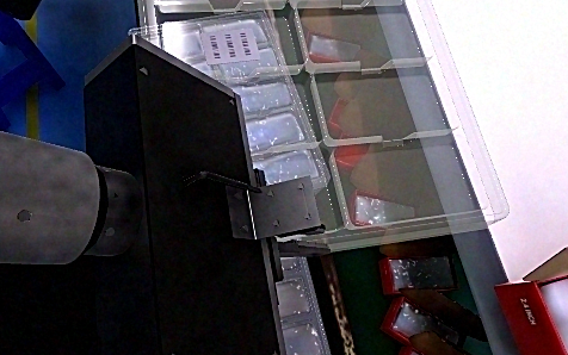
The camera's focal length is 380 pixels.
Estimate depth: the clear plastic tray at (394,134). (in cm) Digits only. 38.2
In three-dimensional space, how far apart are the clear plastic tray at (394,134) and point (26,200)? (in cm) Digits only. 33.1
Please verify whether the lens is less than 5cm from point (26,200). no
